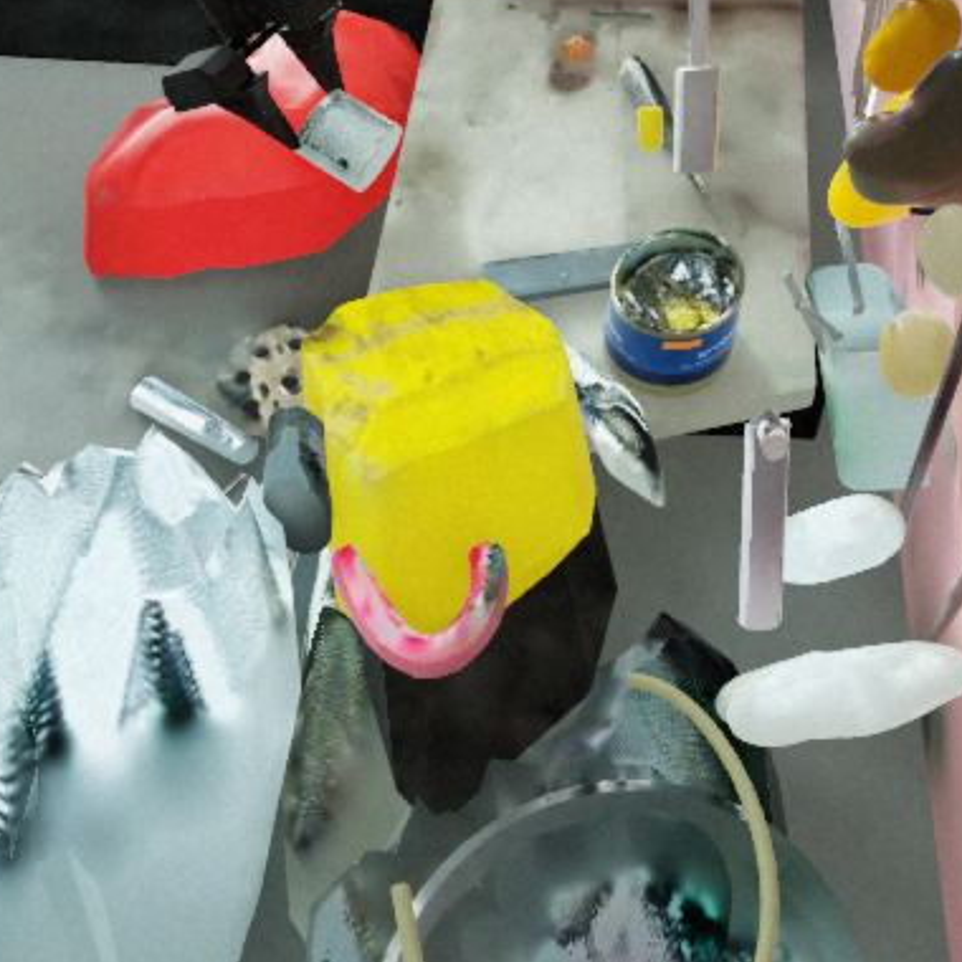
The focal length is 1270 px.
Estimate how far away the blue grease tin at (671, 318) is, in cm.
92.6
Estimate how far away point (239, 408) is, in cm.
105.6
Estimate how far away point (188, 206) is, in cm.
113.3
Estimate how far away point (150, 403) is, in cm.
105.2
